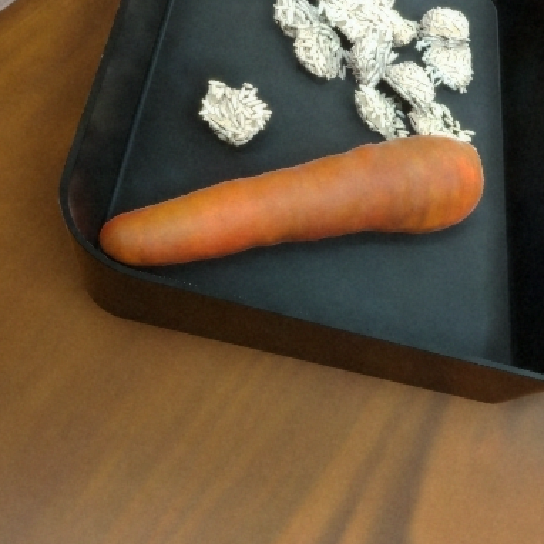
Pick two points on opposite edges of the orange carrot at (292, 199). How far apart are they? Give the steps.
Real span ≈ 14.1 cm
Opposite edges: (107, 223), (482, 176)
Span in the image = √((482 - 107)² + (223 - 176)²) = 378 px
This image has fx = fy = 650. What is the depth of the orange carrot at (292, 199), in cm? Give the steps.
Distance = focal length × real span / span in the image = 650 × 14.1 / 378 = 24.2 cm
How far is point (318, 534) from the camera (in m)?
0.214
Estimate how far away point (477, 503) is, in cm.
24.1
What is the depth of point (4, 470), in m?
0.187
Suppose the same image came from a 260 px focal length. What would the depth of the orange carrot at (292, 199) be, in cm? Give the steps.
Distance = focal length × real span / span in the image = 260 × 14.1 / 378 = 9.7 cm
